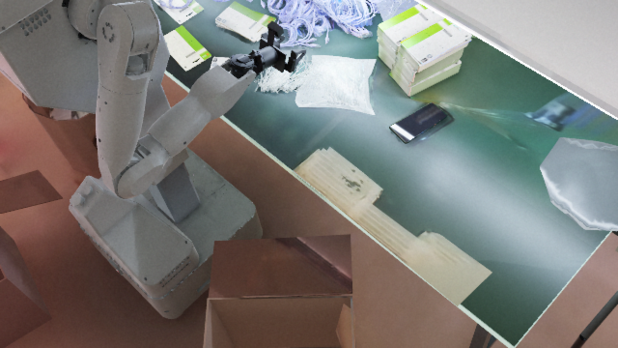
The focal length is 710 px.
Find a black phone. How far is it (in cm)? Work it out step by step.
Position in the image: (411, 124)
Edges: (396, 135), (439, 108)
Size in pixels = sqrt((439 - 396)^2 + (135 - 108)^2) = 51 px
Real size ≈ 16.0 cm
Depth = focal length * real size / size in pixels = 710 * 16.0 / 51 = 222.7 cm
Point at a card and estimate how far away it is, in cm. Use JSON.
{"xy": [182, 50], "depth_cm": 235.3}
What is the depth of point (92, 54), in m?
1.77
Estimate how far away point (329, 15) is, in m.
2.32
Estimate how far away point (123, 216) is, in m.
2.34
